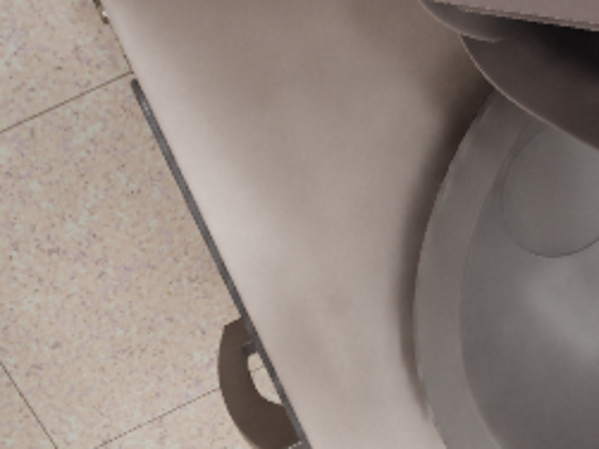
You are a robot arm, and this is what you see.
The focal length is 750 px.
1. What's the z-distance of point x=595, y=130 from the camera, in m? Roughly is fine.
0.10
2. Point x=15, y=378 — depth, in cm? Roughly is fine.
66
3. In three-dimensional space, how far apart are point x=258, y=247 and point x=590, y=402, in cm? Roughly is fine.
14
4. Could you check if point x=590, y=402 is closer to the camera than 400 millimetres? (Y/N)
Y.
